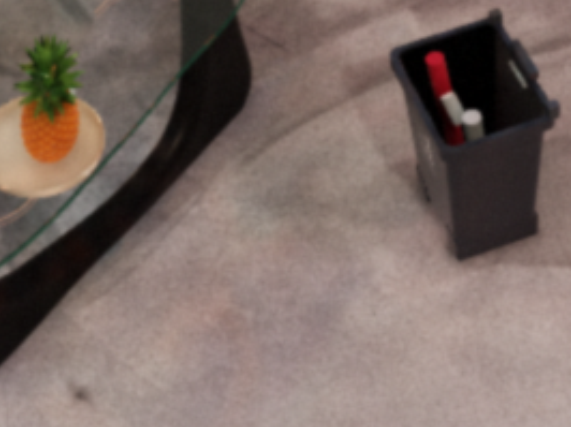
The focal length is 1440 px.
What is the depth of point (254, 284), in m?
2.46
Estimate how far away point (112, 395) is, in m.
2.34
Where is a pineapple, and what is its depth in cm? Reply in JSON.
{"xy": [52, 108], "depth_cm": 207.6}
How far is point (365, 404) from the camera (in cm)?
228.8
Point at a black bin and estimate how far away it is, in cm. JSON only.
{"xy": [475, 151], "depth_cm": 219.8}
